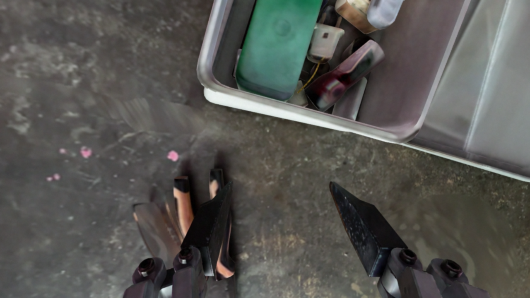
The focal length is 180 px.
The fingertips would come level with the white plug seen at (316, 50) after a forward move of 10 cm.
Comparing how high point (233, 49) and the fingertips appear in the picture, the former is higher.
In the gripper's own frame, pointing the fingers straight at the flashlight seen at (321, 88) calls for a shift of 5 cm right and 6 cm up.
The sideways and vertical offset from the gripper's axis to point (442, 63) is 13 cm right and 8 cm up.
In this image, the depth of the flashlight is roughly 19 cm.
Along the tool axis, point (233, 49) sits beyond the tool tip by 14 cm.
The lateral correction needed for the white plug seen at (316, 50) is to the right.
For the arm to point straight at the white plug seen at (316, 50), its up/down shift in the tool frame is 10 cm up.
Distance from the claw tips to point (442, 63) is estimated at 15 cm.
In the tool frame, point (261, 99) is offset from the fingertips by 1 cm left, 6 cm up and 3 cm forward.
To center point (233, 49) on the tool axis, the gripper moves 5 cm left and 10 cm up.
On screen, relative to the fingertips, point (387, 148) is higher.
